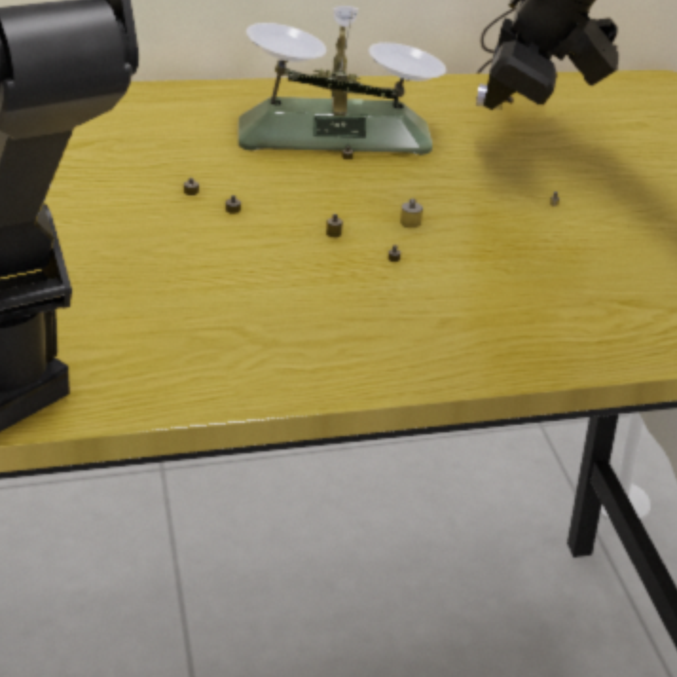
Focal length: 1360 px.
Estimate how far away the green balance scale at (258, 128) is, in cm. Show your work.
Real size: about 14.6 cm
Opposite edges: (334, 149), (337, 5)
Apparent size = sqrt((337 - 334)^2 + (149 - 5)^2) = 144 px
Depth = focal length * real size / apparent size = 1360 * 14.6 / 144 = 137.9 cm
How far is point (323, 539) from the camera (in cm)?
193.1
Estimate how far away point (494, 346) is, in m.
1.120
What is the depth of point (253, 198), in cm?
128.9
